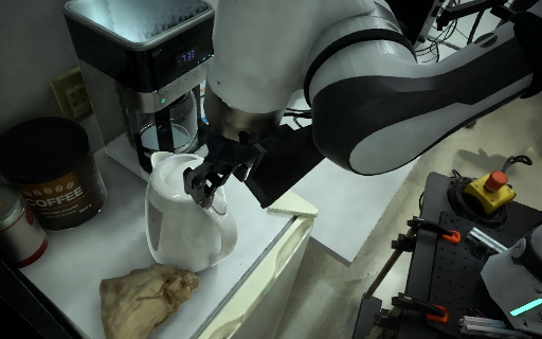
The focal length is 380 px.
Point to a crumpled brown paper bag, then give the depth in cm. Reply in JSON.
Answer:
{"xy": [123, 300], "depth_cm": 62.4}

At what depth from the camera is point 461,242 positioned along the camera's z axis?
0.88 meters

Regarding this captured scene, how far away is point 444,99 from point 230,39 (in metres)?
0.17

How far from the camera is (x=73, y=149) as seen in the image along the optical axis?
2.283 feet

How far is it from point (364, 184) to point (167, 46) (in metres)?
0.70

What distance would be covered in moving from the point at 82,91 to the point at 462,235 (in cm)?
91.6

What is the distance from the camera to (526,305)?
68.6 cm

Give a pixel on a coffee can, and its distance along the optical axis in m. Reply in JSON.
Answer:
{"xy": [55, 213], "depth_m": 0.723}

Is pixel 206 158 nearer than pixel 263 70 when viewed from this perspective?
No

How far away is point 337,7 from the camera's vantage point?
311mm

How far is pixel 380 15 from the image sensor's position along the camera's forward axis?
32.6 centimetres

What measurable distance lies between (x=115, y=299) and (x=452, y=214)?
2.511ft

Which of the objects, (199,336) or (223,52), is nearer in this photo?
(223,52)

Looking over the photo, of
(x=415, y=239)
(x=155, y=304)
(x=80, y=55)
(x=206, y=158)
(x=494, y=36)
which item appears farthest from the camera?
(x=415, y=239)

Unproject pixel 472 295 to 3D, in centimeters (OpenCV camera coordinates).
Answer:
(41.8, 26.0, 79.0)

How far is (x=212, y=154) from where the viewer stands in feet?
1.48

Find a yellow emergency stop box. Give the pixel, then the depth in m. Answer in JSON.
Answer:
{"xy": [486, 203], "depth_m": 0.904}

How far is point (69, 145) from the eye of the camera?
2.301ft

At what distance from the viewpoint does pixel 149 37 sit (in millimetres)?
610

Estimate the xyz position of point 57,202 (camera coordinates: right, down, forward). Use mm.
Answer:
(-394, 62, 704)

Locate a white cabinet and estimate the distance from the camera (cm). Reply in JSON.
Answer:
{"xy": [268, 291], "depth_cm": 77.4}
